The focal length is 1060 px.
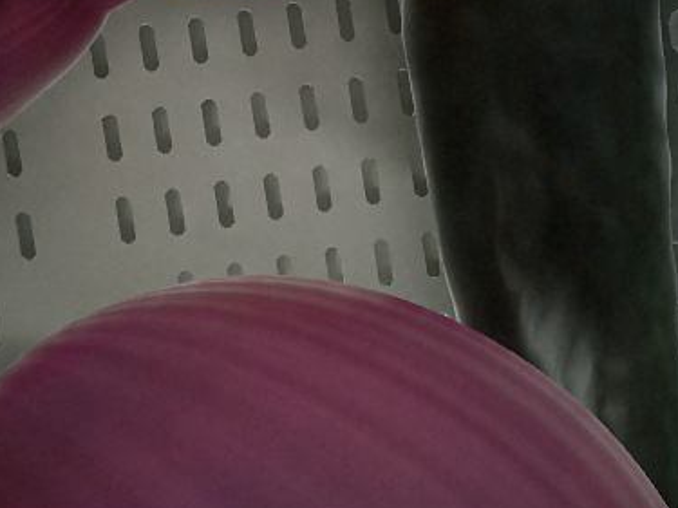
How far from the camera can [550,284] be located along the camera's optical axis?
0.167 metres

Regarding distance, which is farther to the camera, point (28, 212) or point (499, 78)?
point (28, 212)

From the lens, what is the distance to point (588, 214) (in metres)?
0.163

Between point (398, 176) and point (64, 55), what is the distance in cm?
7.0

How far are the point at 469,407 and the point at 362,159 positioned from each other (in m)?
0.120

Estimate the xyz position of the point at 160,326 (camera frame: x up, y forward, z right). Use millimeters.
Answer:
(-5, 79, -13)

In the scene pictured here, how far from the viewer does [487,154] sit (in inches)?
6.50

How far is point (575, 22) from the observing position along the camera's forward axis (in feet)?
0.515

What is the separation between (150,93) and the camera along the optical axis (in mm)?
187

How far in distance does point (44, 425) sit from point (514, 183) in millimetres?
107

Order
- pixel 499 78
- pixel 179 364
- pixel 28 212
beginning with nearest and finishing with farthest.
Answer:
1. pixel 179 364
2. pixel 499 78
3. pixel 28 212

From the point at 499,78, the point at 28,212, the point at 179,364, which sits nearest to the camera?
the point at 179,364

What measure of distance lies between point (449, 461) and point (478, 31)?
0.103 meters

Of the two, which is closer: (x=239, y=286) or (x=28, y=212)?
(x=239, y=286)

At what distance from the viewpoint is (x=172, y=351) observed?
7.5 cm

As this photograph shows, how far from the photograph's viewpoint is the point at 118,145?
0.191m

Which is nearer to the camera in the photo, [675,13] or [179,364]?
[179,364]

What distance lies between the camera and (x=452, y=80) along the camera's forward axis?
0.165 m

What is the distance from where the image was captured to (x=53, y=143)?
186 millimetres

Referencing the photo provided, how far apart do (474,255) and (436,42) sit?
35 mm

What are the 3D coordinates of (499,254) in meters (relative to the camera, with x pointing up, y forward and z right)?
(0.000, 0.168, 0.025)

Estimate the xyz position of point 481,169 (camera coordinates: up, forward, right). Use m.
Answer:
(0.013, 0.166, 0.022)

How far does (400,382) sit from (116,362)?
20 millimetres
